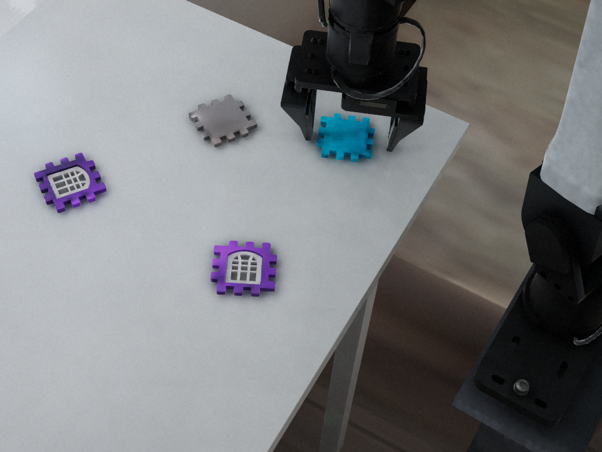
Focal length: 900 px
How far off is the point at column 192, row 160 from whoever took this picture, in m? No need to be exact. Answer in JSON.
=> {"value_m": 0.82}
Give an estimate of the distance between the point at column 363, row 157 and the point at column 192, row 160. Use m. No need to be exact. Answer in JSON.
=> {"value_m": 0.16}
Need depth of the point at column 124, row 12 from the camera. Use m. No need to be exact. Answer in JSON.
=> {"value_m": 0.94}
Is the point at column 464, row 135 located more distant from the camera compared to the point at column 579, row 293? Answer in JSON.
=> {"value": true}
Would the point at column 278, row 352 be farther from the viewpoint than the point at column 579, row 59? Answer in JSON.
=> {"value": true}
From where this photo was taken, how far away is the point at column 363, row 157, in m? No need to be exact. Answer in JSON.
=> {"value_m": 0.83}
